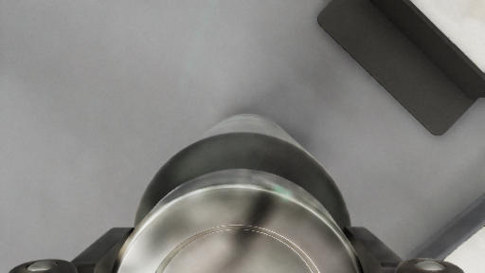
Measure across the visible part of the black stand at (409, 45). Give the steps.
True size ~ 5.6 cm
Edges: (377, 80), (433, 22)
Size in the image = sqrt((433 - 377)**2 + (80 - 22)**2) = 81 px
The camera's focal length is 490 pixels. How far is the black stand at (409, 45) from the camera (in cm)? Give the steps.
Distance = focal length * true size / size in the image = 490 * 5.6 / 81 = 33.9 cm
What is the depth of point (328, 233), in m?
0.10
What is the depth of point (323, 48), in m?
0.37
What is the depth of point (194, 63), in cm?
36.9
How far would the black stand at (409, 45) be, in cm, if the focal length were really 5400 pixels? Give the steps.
Distance = focal length * true size / size in the image = 5400 * 5.6 / 81 = 373.3 cm
